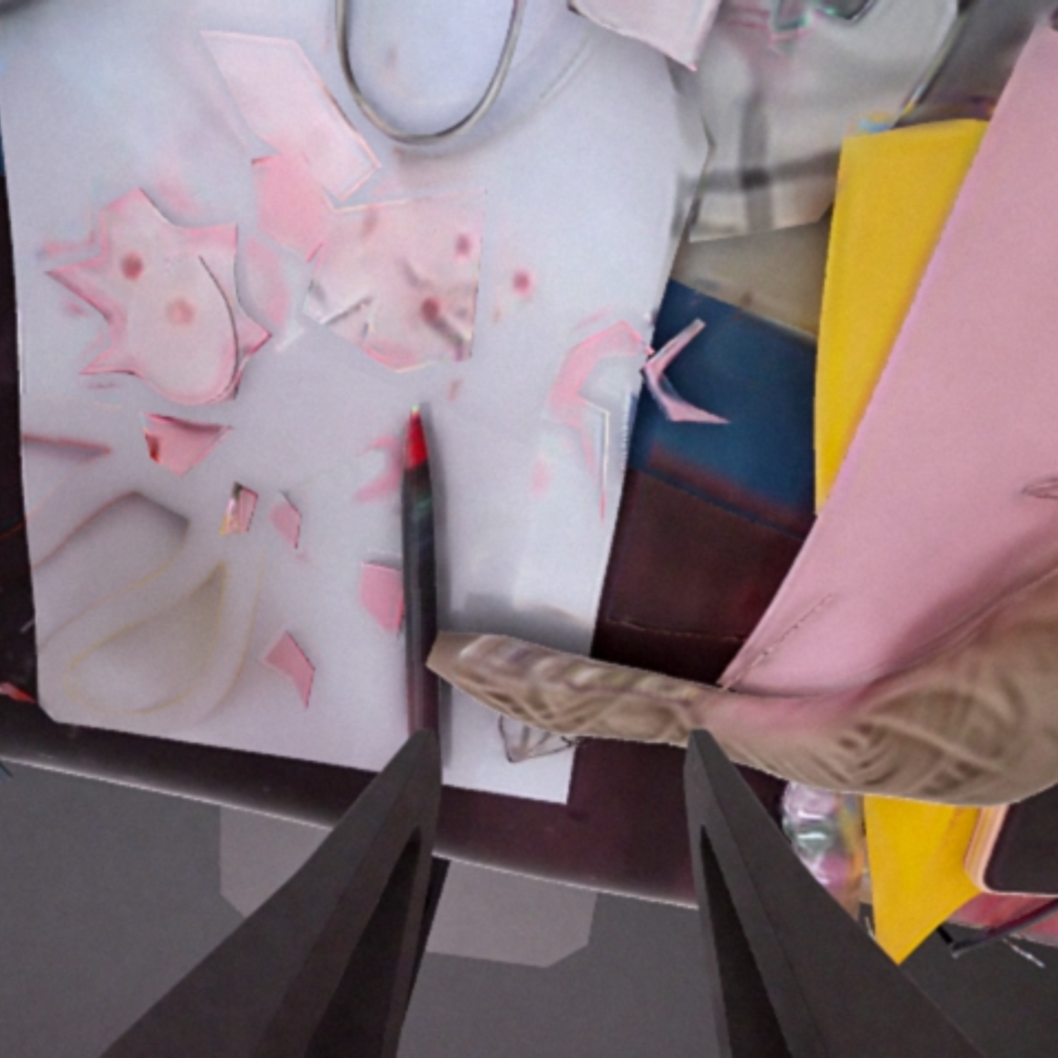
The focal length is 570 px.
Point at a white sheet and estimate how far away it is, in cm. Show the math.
Position in the image: (587, 258)
Opposite edges: (348, 90), (348, 766)
Apparent span = 766 − 90 = 676 px
Physical span ≈ 23.3 cm
Distance = focal length × physical span ÷ apparent span = 570 × 23.3 ÷ 676 = 19.6 cm
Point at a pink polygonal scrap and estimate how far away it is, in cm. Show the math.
Position in the image: (300, 214)
Opposite edges: (265, 233), (306, 173)
Apparent span = √((306 − 265)² + (233 − 173)²) = 73 px
Physical span ≈ 2.3 cm
Distance = focal length × physical span ÷ apparent span = 570 × 2.3 ÷ 73 = 18.0 cm
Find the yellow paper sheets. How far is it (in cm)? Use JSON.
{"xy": [913, 166], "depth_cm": 16.2}
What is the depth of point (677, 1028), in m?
1.312
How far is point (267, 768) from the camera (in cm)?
23.0
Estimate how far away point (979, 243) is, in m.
0.167
